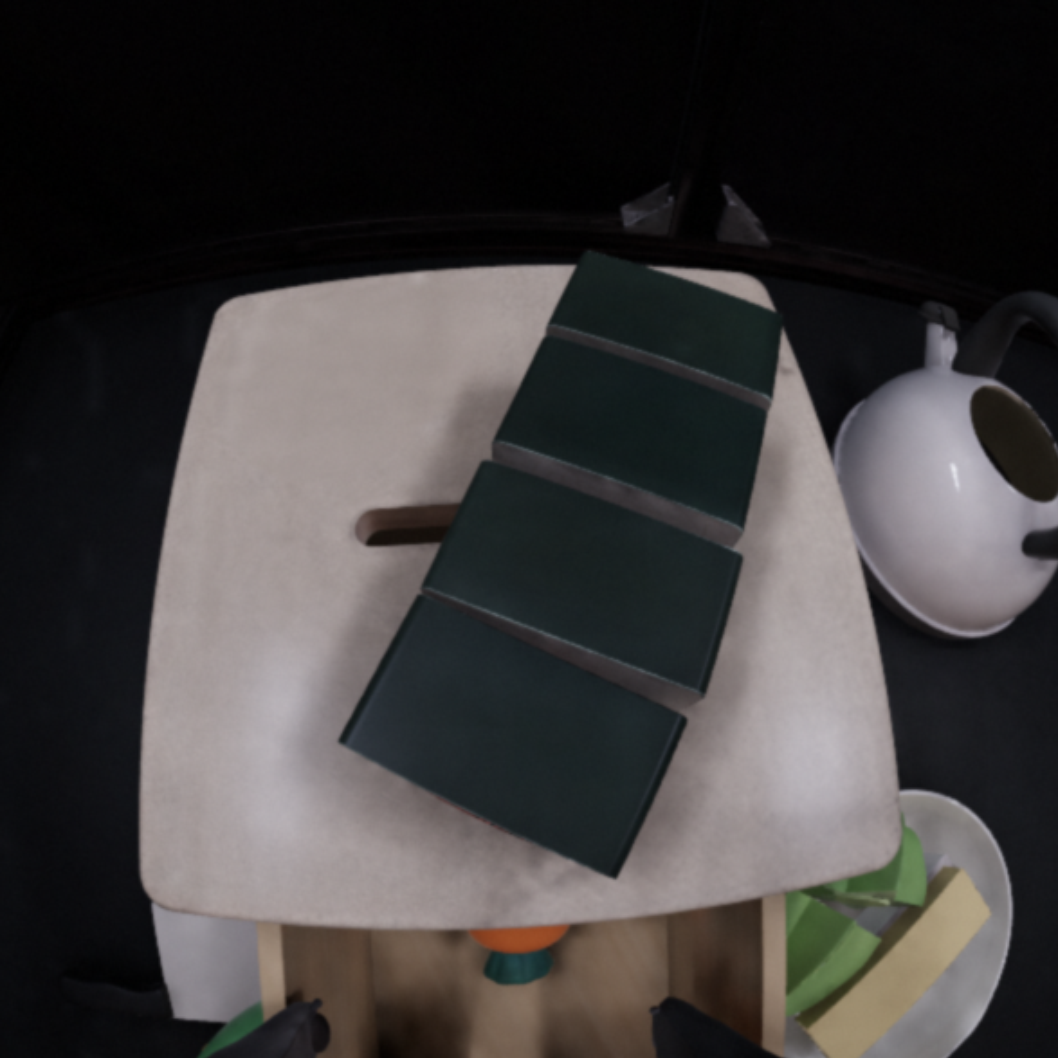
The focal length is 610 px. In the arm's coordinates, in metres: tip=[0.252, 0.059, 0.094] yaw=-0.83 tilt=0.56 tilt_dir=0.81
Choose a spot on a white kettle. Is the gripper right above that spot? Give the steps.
White kettle: pixel (950, 438)
Where the gripper would land: (493, 950)
Error right in the image ≈ 0.169 m
Error up in the image ≈ 0.155 m
Image right, in the arm's axes = (cos(yaw), sin(yaw)) = (cos(-0.83), sin(-0.83)) = (0.675, -0.738)
Image up, in the arm's axes = (-sin(yaw), cos(yaw)) = (0.738, 0.675)
Move = error right × image right + error up × image up = 0.169 × (0.675, -0.738) + 0.155 × (0.738, 0.675) = (0.228, -0.020) m
New position = tip + move = (0.252, 0.059) + (0.228, -0.020) = (0.480, 0.039) m
Length of the move = √(0.228² + (-0.020)²) = 0.229 m
Lined up (within 0.02 m)? 0.229 ≥ 0.02, so no
